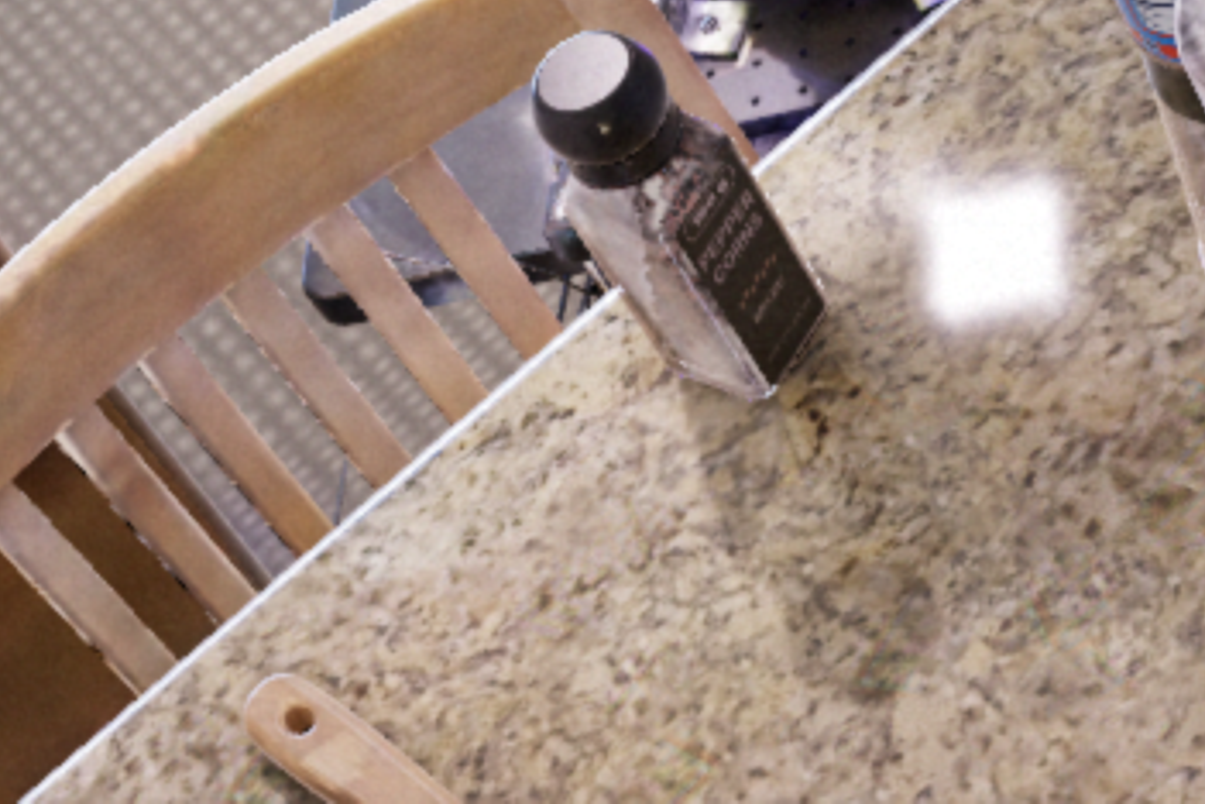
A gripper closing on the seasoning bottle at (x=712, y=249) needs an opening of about 0.2 ft.
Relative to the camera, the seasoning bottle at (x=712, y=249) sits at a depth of 5.0 ft.
